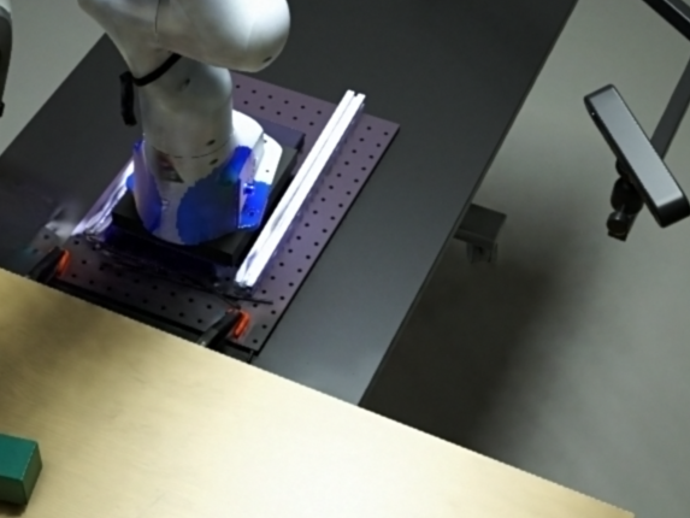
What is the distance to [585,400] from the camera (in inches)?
110.48

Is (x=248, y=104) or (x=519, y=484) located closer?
(x=519, y=484)

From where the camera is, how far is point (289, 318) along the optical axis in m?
1.857

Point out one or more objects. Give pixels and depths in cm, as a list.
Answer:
- green block (21,461): 154.0 cm

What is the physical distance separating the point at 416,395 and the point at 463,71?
82.6 cm

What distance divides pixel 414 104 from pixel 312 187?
25.1cm

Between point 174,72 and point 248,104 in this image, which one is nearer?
point 174,72

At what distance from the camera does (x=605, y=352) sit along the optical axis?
2884mm

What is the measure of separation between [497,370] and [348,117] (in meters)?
0.949

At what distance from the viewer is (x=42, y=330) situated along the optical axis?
171.6 cm

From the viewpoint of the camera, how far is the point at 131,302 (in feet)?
6.053

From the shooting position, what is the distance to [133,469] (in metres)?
1.600

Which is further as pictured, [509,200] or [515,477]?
[509,200]

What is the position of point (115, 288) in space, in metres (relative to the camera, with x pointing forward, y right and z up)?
(1.859, -0.291, -0.037)

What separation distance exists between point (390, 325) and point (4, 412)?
49.7 cm

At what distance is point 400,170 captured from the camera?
203.4 centimetres

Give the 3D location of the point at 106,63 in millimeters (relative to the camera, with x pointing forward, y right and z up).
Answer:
(2147, -349, 286)

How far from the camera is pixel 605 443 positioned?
2743 mm
